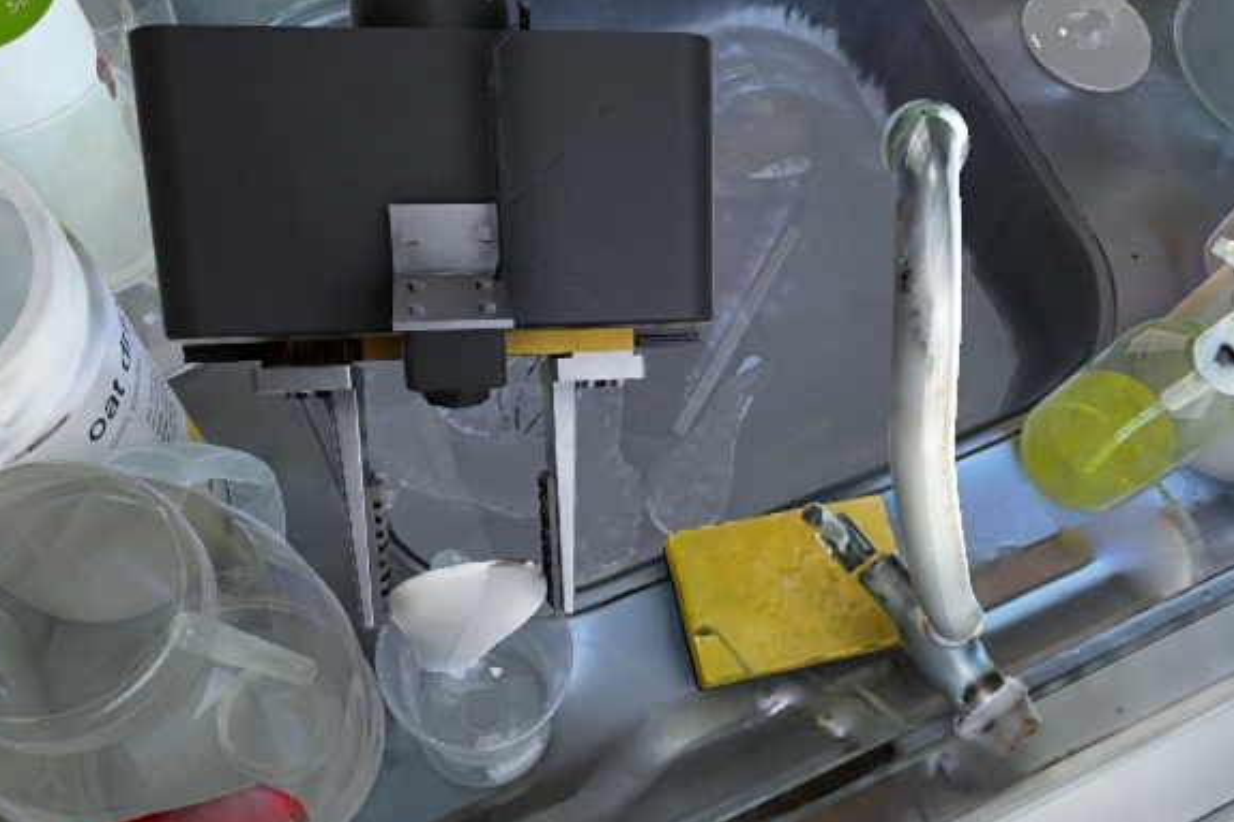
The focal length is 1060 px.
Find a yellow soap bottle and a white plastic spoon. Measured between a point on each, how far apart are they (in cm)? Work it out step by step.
Yellow soap bottle: pixel (1091, 445), depth ≈ 48.3 cm
White plastic spoon: pixel (492, 608), depth ≈ 29.9 cm
Difference across the image ≈ 25.5 cm
Depth difference = 48.3 − 29.9 = 18.4 cm
Total distance = √(difference across the image² + depth difference²) = √(25.5² + 18.4²) = 31.4 cm
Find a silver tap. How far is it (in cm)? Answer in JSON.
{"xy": [923, 451], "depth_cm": 26.9}
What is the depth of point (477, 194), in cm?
27.0
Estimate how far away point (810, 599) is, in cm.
47.8
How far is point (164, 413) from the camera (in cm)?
38.2
